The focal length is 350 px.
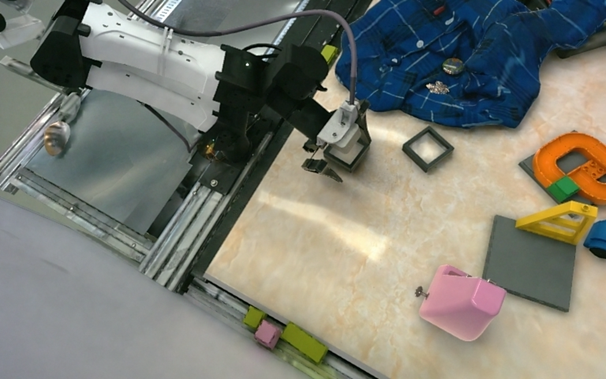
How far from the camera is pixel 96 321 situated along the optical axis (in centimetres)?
26.3

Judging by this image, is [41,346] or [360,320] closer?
[41,346]

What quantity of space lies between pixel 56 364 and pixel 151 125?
2.446ft

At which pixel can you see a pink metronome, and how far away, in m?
(453, 300), 0.443 m

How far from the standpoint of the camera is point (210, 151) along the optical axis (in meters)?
0.773

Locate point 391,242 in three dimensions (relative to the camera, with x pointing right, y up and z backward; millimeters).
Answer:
(163, -98, -633)

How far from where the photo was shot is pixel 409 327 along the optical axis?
0.572m

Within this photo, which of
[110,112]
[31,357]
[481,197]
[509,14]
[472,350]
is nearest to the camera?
[31,357]

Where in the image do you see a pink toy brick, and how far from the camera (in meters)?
(266, 333), 0.573 meters

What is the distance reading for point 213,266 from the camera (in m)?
0.664

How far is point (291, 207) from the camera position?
2.265 feet

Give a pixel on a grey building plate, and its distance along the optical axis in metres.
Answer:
(551, 283), 0.555 metres

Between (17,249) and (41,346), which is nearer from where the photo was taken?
(41,346)

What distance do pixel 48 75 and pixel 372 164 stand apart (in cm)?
55.9

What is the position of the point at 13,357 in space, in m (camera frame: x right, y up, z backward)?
(-0.132, -0.076, -0.157)

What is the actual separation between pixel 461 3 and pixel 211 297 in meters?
0.792

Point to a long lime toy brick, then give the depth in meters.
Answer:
(312, 353), 0.570 meters

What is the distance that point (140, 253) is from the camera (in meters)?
0.695

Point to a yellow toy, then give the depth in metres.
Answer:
[584,225], 0.513 metres

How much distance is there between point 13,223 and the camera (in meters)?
0.448

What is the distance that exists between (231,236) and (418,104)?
471 mm

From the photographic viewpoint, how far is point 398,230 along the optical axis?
0.640 m
